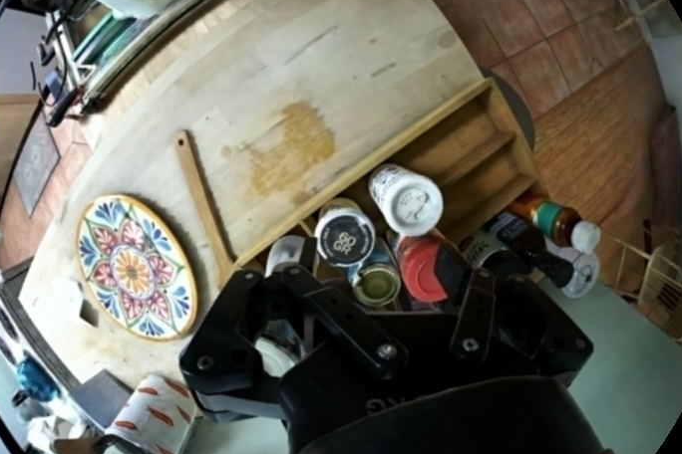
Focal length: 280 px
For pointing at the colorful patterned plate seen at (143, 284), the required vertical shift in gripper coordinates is down.
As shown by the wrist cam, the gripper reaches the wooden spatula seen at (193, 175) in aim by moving up.
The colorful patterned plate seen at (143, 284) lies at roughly 38 cm from the camera.
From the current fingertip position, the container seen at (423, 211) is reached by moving 5 cm right, 1 cm up and 5 cm forward.
